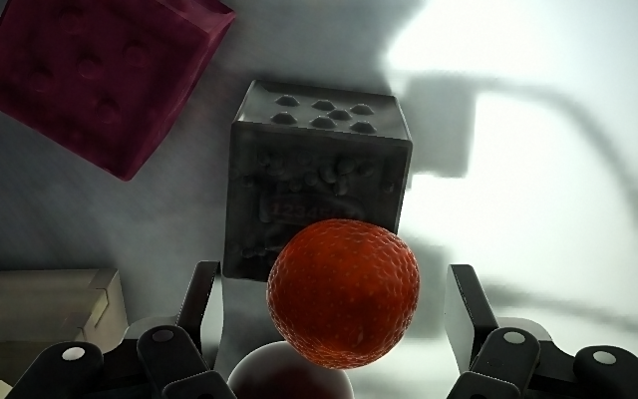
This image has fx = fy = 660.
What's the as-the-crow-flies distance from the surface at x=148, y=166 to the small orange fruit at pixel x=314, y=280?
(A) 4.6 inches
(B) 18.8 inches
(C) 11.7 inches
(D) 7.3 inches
A
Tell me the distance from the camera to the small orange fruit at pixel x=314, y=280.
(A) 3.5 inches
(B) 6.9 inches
B
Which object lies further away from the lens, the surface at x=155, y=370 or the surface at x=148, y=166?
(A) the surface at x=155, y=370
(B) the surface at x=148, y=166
B
